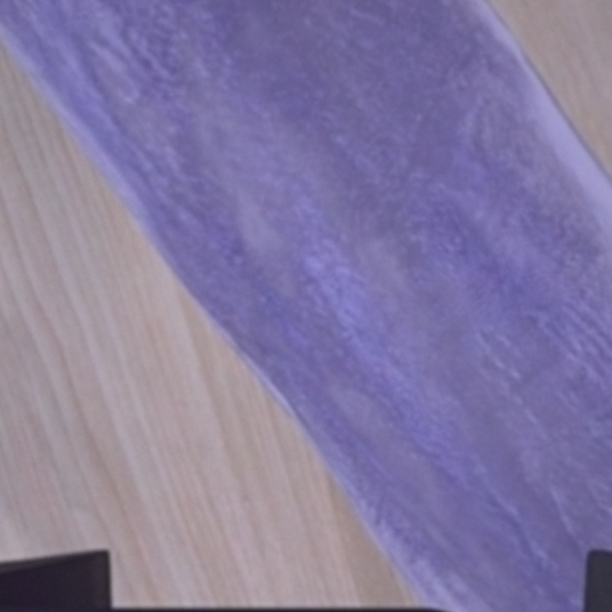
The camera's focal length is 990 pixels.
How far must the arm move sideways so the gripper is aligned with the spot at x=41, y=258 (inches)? Left 3.5 inches
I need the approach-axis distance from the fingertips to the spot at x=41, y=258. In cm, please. 16.5 centimeters
